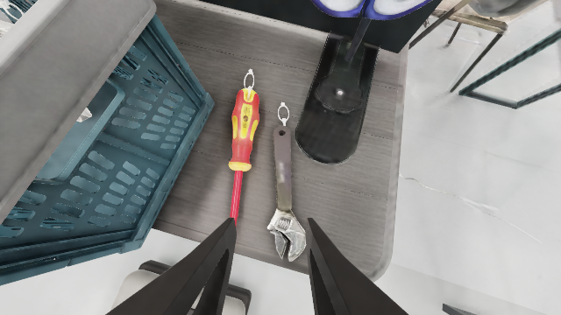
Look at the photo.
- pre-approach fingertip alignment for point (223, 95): Left 2.9 inches, up 1.9 inches.
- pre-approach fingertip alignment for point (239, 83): Left 2.1 inches, up 2.5 inches.
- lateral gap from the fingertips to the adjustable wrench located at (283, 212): Right 0.3 inches.
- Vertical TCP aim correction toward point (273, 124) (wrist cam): Up.
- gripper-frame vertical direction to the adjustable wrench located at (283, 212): Down.
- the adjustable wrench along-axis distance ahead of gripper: 3.1 inches.
